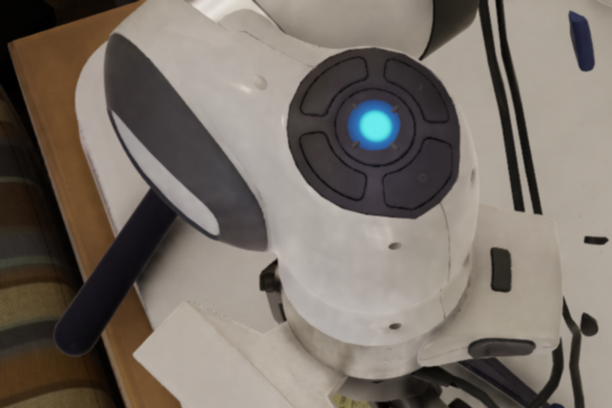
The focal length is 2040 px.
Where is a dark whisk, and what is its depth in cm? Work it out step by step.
Location: (71, 335)
Edges: (97, 264), (131, 286)
Size in the image = √((131 - 97)² + (286 - 264)²) = 40 px
Physical size ≈ 2.3 cm
Depth = focal length · physical size / size in the image = 2040 · 2.3 / 40 = 117.3 cm
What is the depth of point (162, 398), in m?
1.172
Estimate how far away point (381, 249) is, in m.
0.808
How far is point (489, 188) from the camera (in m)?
1.191
